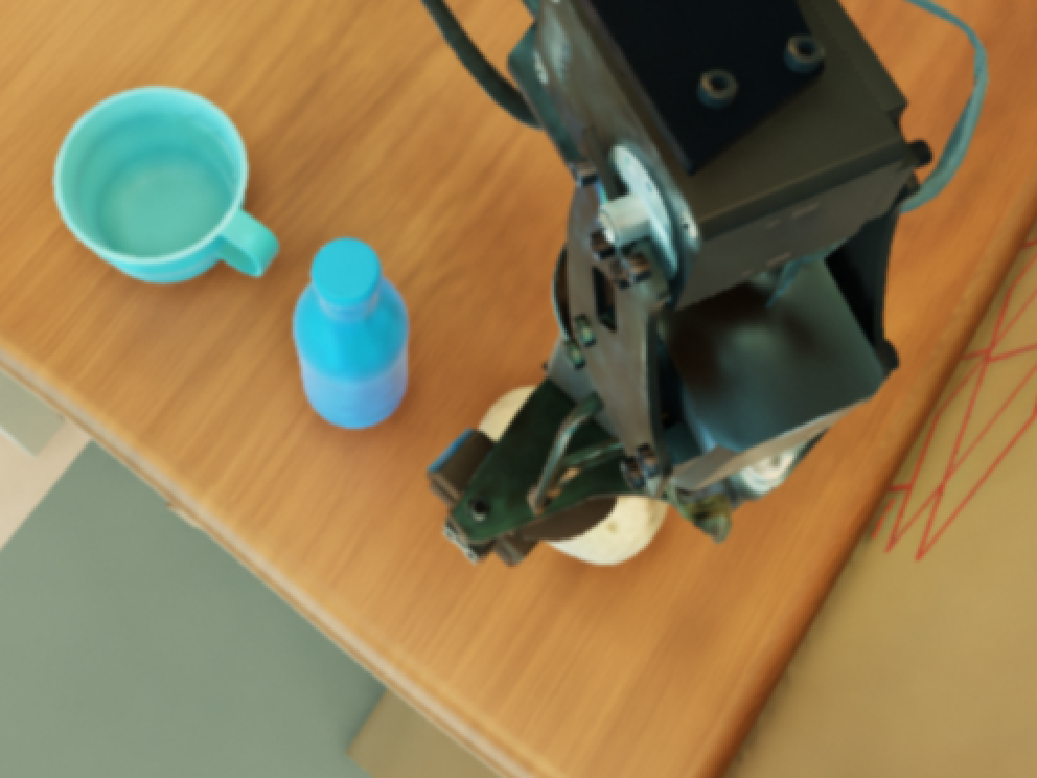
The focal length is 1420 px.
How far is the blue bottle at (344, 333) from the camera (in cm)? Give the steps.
Actual size ≈ 3.1 cm
Endpoints: (293, 333), (407, 333)
Size in pixels = 407 − 293 = 114 px
Distance = focal length × actual size / size in pixels = 1420 × 3.1 / 114 = 38.6 cm
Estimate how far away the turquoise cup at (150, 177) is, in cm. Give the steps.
Actual size ≈ 6.2 cm
Endpoints: (121, 92), (187, 280)
Size in pixels = √((187 − 121)² + (280 − 92)²) = 199 px
Distance = focal length × actual size / size in pixels = 1420 × 6.2 / 199 = 44.2 cm
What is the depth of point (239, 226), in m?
0.423
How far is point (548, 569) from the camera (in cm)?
42.7
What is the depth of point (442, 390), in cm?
44.7
